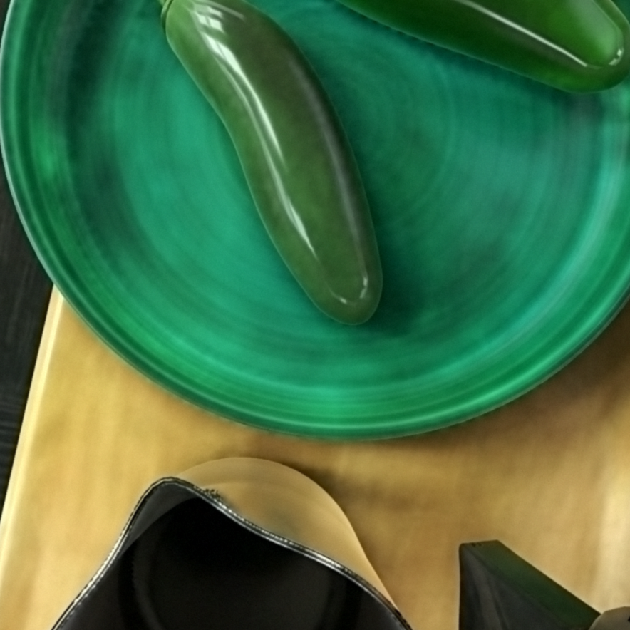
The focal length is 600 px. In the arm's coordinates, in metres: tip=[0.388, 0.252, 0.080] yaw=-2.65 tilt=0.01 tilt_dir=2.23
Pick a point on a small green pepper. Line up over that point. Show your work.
Small green pepper: pixel (292, 167)
Going straight down, the gripper lands at: (227, 509)
Gap right in the picture ≈ 0.017 m
Gap up in the picture ≈ 0.093 m
Picture right, in the arm's axes = (cos(yaw), sin(yaw)) = (cos(-2.65), sin(-2.65)) = (-0.882, -0.472)
Picture up, in the arm's axes = (-sin(yaw), cos(yaw)) = (0.472, -0.882)
Move = gap right * picture right + gap up * picture up = 0.017 * (-0.882, -0.472) + 0.093 * (0.472, -0.882) = (0.029, -0.090) m
Goal = tip + move = (0.388, 0.252) + (0.029, -0.090) = (0.417, 0.162) m
Length of the move = sqrt(0.029^2 + (-0.090)^2) = 0.095 m
Lined up before the move (within 0.02 m)? 0.095 >= 0.02, so no
